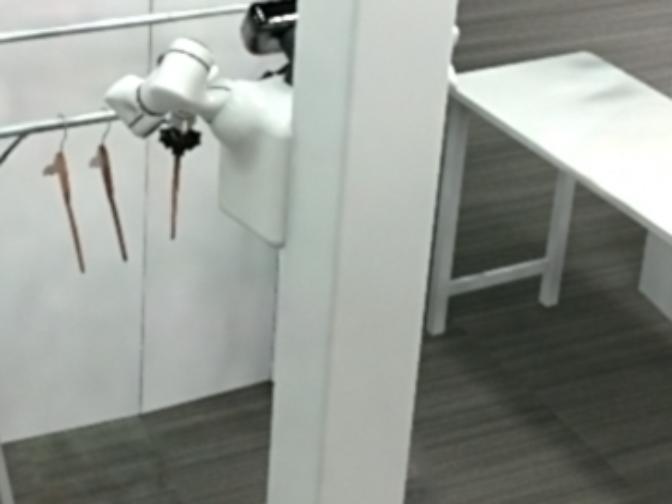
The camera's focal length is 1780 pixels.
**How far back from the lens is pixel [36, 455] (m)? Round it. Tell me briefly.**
4.7 m from the camera.

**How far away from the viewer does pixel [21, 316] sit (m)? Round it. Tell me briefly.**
4.5 m, roughly.

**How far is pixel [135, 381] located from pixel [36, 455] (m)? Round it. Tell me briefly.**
Somewhere around 0.3 m.

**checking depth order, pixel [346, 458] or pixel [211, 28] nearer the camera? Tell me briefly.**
It looks like pixel [346, 458] is nearer.

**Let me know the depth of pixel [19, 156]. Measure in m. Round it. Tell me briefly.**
It's about 4.3 m away.

